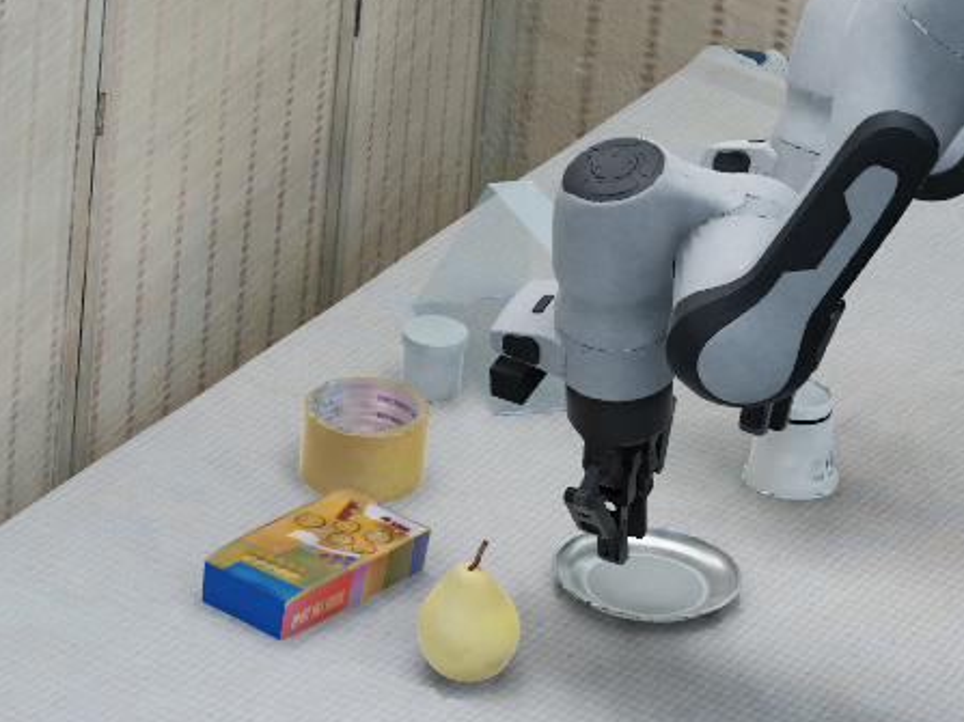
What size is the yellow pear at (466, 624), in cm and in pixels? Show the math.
True size ~ 8.1 cm
Edges: (446, 573), (489, 678)
Size in the image = sqrt((489 - 446)**2 + (678 - 573)**2) = 113 px
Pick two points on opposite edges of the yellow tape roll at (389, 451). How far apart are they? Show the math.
True size ~ 9.2 cm
Edges: (301, 432), (426, 444)
Size in the image = sqrt((426 - 301)**2 + (444 - 432)**2) = 126 px
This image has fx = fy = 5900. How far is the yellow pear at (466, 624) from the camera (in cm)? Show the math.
Distance from the camera = focal length * true size / size in the image = 5900 * 8.1 / 113 = 422.9 cm
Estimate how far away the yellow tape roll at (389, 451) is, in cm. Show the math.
Distance from the camera = focal length * true size / size in the image = 5900 * 9.2 / 126 = 430.8 cm
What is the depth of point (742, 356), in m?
3.942
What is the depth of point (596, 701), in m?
4.139
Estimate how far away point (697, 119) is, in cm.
501.9
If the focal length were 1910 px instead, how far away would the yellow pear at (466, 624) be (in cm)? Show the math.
Distance from the camera = focal length * true size / size in the image = 1910 * 8.1 / 113 = 136.9 cm
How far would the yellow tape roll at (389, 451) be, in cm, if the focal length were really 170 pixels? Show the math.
Distance from the camera = focal length * true size / size in the image = 170 * 9.2 / 126 = 12.4 cm
